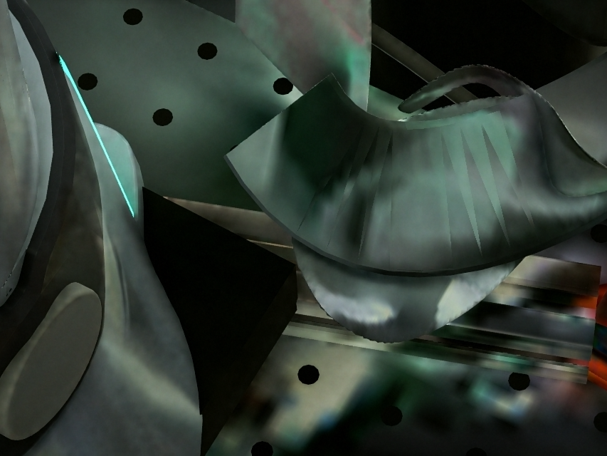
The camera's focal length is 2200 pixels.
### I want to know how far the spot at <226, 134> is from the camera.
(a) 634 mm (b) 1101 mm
a

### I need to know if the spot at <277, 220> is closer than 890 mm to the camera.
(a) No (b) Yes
b

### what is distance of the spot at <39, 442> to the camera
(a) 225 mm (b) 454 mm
b

